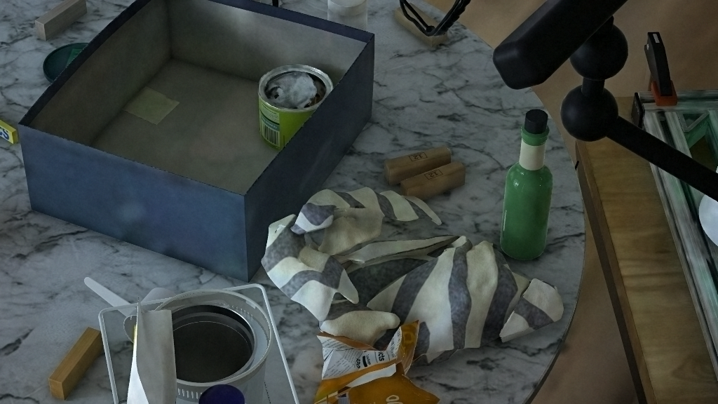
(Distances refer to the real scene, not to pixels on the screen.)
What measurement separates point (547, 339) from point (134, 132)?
54.1 centimetres

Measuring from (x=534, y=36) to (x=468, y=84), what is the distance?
38.03 inches

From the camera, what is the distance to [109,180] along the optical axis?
1.632 meters

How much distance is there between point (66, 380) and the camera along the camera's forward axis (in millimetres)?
1512

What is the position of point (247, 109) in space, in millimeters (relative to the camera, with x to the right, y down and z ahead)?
(-128, -107, 1848)

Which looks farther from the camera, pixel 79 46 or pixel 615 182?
pixel 79 46

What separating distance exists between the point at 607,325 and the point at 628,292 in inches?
38.11

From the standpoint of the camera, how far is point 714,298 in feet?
5.315

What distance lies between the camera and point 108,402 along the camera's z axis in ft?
4.988

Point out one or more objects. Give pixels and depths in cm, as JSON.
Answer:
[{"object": "striped cloth", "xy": [460, 280], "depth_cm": 157.5}, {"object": "green bottle", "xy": [520, 244], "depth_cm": 165.3}, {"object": "wooden block", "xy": [57, 20], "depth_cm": 194.5}]

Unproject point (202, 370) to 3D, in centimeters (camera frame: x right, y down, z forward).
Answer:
(-14.4, 15.6, 147.9)

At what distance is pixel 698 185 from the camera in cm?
103.6

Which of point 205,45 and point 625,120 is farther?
point 205,45

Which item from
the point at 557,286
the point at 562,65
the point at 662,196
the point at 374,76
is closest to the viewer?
the point at 557,286

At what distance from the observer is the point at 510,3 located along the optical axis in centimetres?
331.0

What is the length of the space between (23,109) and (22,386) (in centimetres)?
42.7

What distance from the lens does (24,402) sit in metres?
1.520

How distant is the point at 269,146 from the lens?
1799mm
